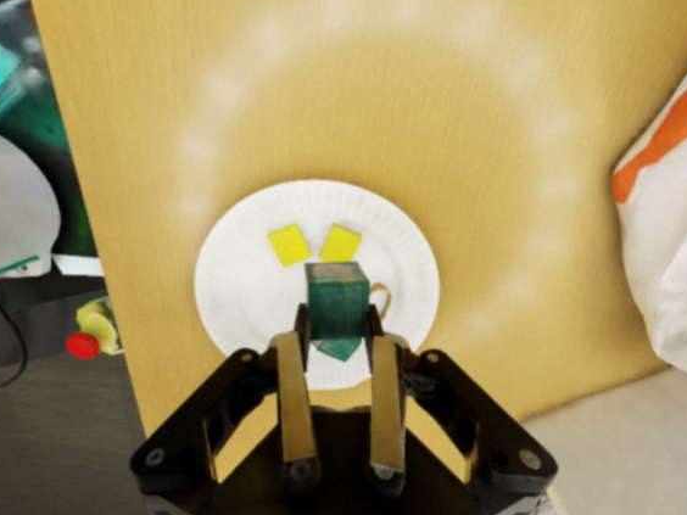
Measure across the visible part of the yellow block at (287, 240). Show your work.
Real size: about 3.4 cm
Endpoints: (281, 227), (298, 262)
Size in the image = sqrt((298 - 281)^2 + (262 - 227)^2) = 39 px
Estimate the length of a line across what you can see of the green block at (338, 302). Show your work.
Real size: about 4.8 cm
Endpoints: (336, 261), (340, 339)
Size in the image = sqrt((340 - 336)^2 + (339 - 261)^2) = 78 px
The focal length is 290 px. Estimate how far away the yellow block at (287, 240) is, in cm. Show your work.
Depth = focal length * real size / size in the image = 290 * 3.4 / 39 = 25.3 cm
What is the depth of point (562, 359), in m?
0.32
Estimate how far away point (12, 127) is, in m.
0.29
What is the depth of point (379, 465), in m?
0.08
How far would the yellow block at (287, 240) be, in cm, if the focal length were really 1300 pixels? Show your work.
Depth = focal length * real size / size in the image = 1300 * 3.4 / 39 = 113.3 cm
